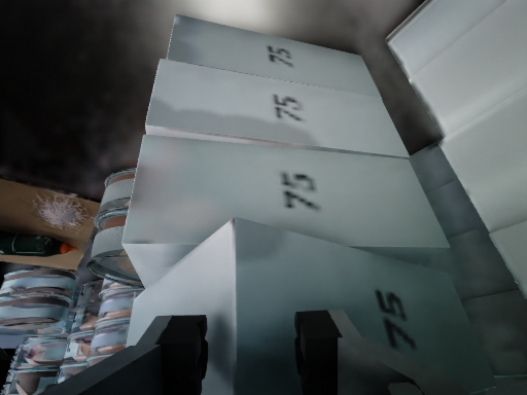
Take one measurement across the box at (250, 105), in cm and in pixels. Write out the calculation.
Physical span ~ 16.9 cm
Edges: (151, 96), (392, 120)
Span in pixels = sqrt((392 - 151)**2 + (120 - 96)**2) = 242 px
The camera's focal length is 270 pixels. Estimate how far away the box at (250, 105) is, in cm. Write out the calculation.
Distance = focal length * physical span / span in pixels = 270 * 16.9 / 242 = 18.9 cm
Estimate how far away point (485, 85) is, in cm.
16.4
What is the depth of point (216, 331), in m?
0.087
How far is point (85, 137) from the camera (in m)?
0.320
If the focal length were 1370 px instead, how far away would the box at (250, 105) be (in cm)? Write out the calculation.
Distance = focal length * physical span / span in pixels = 1370 * 16.9 / 242 = 95.7 cm
